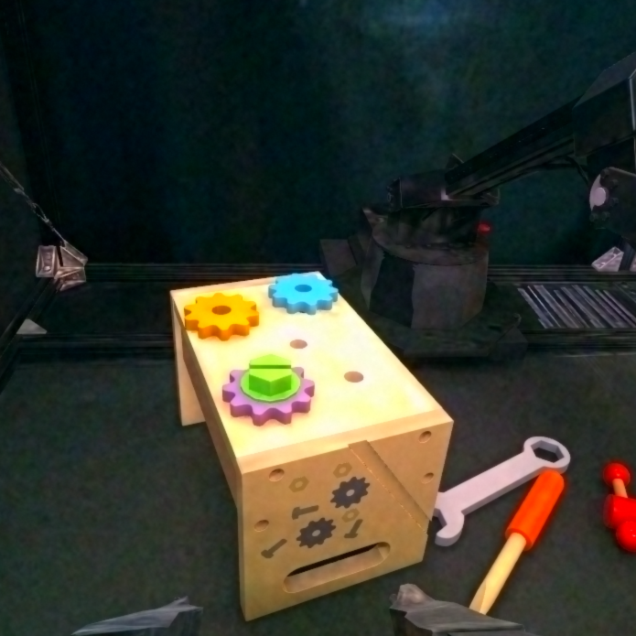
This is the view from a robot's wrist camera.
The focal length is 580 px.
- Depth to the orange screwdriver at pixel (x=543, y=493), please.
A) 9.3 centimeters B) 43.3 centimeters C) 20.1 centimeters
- B
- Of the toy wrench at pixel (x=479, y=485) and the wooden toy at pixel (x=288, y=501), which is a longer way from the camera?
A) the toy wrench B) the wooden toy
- A
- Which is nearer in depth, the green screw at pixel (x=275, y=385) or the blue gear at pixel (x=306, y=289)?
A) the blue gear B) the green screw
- B
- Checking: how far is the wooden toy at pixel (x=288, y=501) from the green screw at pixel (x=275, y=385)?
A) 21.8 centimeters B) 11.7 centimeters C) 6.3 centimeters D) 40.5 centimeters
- C
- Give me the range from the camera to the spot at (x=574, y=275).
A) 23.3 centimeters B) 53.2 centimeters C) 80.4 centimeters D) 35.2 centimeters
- C
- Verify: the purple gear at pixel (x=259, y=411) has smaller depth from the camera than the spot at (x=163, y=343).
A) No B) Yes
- B
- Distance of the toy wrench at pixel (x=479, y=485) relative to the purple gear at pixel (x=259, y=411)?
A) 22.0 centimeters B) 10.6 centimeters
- A
